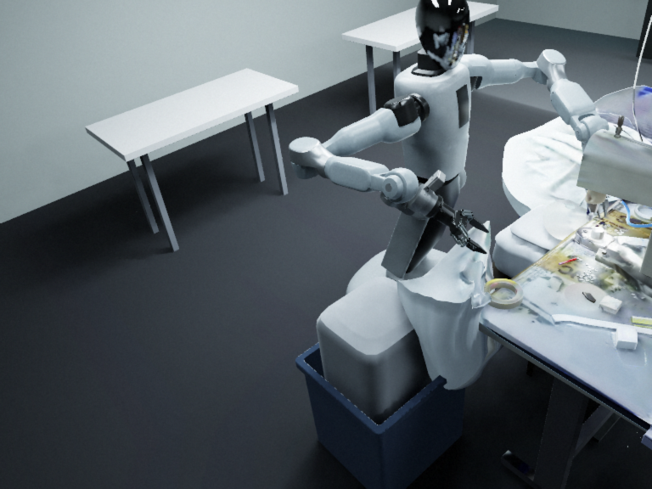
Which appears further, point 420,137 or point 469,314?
point 420,137

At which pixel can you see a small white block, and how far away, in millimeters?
(631, 339), 1433 millimeters

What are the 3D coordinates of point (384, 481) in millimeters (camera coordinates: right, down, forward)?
(193, 790, 1838)

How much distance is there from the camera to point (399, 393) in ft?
5.863

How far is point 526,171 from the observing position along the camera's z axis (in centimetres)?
249.4

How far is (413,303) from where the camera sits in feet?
5.369

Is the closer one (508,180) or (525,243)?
(525,243)

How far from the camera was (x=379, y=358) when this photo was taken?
1.644 metres

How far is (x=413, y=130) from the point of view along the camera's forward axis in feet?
5.757

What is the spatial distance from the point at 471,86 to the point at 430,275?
30.99 inches

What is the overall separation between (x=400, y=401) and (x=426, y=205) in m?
0.709

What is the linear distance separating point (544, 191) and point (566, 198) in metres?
0.099

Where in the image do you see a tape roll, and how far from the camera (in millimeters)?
[496,302], 1605 millimeters

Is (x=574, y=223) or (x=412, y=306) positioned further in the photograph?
(x=574, y=223)

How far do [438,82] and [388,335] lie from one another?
2.686ft

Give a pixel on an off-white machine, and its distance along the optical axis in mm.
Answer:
(605, 149), 1578 mm

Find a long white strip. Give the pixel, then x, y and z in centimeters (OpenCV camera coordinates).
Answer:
(567, 317), at (67.8, 20.4, 155.2)

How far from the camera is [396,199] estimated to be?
147.3 cm

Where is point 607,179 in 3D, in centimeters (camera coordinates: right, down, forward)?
(81.7, -18.8, 160.3)

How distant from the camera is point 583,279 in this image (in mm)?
1671

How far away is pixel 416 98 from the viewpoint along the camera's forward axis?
1.777m

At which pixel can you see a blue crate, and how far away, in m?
[345,437], 1.915 m
